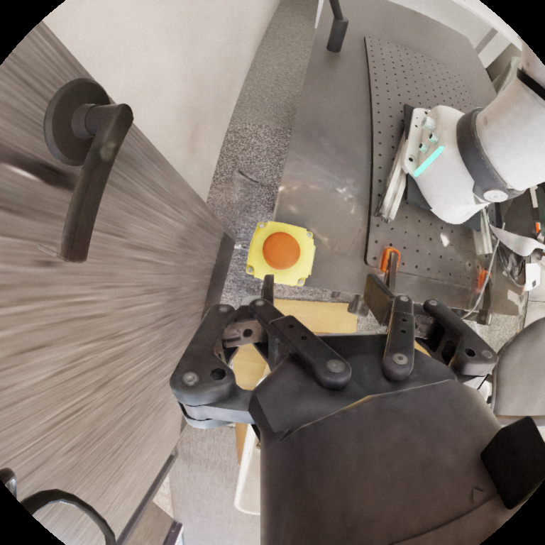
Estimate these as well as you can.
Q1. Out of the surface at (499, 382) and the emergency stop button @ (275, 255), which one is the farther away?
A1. The surface at (499, 382).

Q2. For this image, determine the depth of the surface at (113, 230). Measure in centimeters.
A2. Approx. 25.7 cm.

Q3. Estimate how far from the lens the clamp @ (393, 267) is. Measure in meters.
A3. Approx. 0.304 m.

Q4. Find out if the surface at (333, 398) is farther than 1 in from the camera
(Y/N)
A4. Y.

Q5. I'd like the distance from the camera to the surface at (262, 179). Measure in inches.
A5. Approx. 43.2 in.

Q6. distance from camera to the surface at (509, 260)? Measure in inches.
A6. Approx. 12.7 in.

